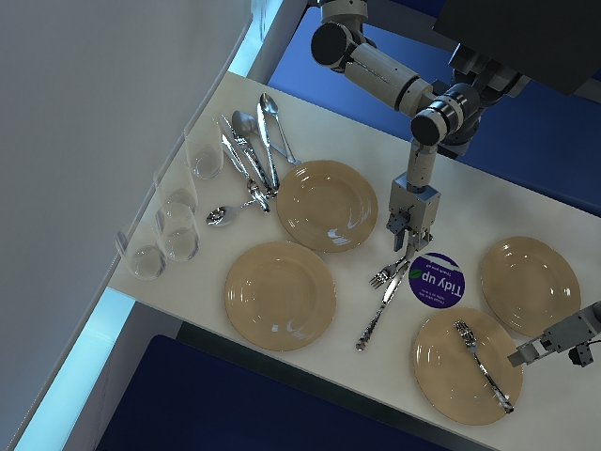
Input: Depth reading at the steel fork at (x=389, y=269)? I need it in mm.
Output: 1026 mm
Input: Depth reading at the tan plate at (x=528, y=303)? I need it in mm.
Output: 1037 mm
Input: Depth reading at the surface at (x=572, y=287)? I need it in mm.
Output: 1048 mm
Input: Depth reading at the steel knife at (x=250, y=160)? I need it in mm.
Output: 1090 mm
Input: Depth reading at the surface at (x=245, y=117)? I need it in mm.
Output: 1103 mm
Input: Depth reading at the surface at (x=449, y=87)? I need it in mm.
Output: 817 mm
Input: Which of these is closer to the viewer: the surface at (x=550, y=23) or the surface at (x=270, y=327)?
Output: the surface at (x=550, y=23)
